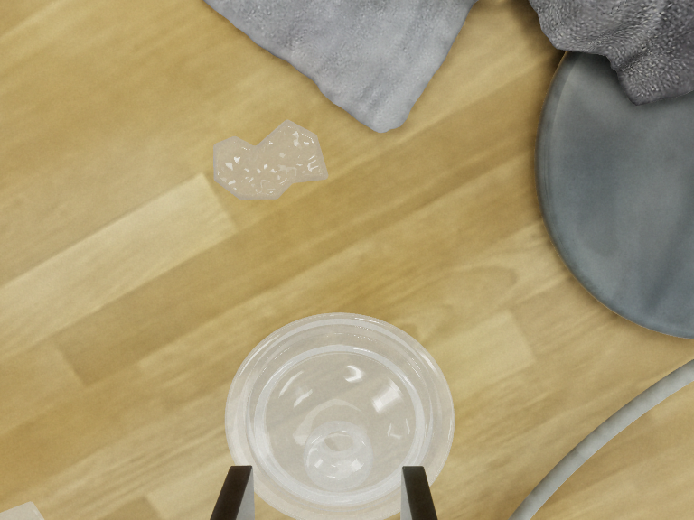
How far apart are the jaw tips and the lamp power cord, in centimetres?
10.7 cm.
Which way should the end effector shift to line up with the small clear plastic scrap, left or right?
Left.
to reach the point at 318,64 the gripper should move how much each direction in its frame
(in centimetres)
Left 0.4 cm / up 14.3 cm / forward 4.6 cm.
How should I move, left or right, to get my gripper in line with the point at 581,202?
Right.
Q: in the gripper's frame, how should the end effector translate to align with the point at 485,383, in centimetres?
Right 6.5 cm / up 1.5 cm.
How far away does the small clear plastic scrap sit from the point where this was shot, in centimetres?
19.1 cm.
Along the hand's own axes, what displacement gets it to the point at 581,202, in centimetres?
Right 9.5 cm / up 9.2 cm / forward 4.0 cm.
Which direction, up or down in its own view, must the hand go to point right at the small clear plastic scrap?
Up.
